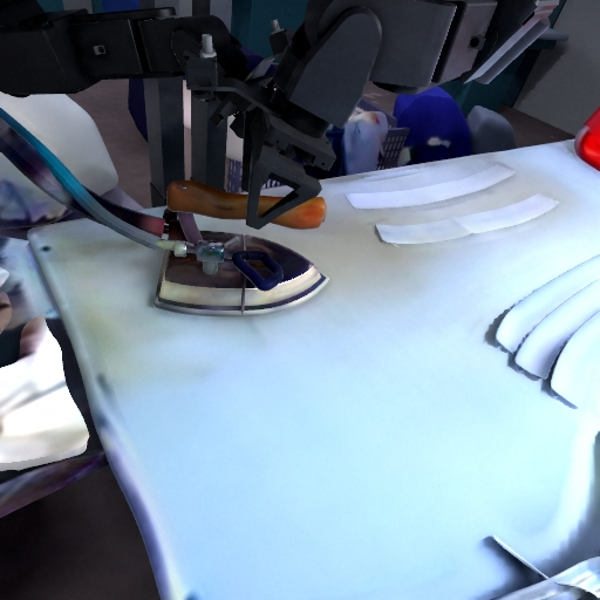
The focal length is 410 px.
Camera-to-spot at <25, 360> range? Answer in a sentence.
=> I'd say 35.2 centimeters.
I want to know how far the white fabric strip at <527, 315> is from the camera. Tell me briefly.
=> 52.8 centimeters or so.
Report the depth value at the spot at <11, 33>. Tell me briefly.
=> Roughly 54.0 centimeters.
distance from camera to the spot at <8, 486>? Answer in a sentence.
=> It's 27.9 centimeters away.
how far is the spot at <530, 318> from the white fabric strip at <527, 315> in real life
Answer in a sentence.
=> It's about 0.4 centimeters.
Any idea how far the spot at <8, 486> is from the spot at <155, 45>? Answer in a sentence.
=> It comes to 52.1 centimeters.
How far are the spot at <25, 360> and the spot at <11, 33> from each other? Tell me briefly.
=> About 47.0 centimeters.
